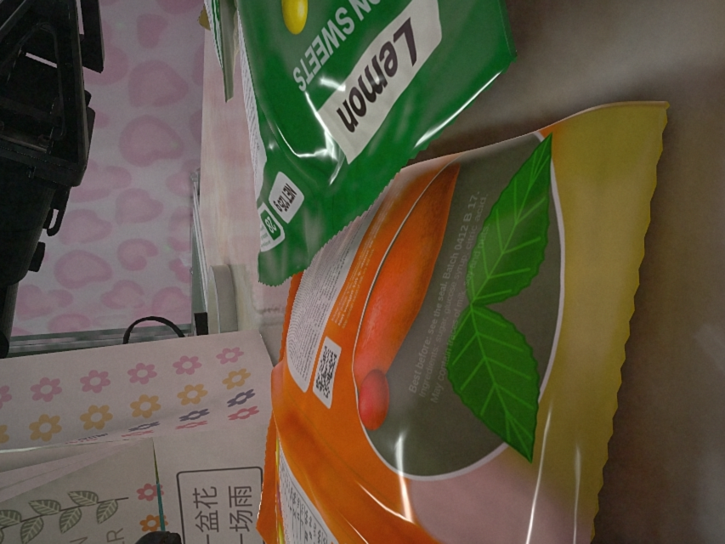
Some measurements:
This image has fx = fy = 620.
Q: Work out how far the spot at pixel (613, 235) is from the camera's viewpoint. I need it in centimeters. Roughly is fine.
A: Estimated at 7 cm.
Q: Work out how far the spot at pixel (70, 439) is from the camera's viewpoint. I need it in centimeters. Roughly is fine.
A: Estimated at 31 cm.
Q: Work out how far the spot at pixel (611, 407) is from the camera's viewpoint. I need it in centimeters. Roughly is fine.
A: Estimated at 7 cm.
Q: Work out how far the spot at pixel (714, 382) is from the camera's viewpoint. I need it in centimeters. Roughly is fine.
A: Estimated at 7 cm.
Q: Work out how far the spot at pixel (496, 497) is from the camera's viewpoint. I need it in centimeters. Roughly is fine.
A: Estimated at 9 cm.
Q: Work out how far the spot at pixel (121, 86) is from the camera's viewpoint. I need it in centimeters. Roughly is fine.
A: Estimated at 68 cm.
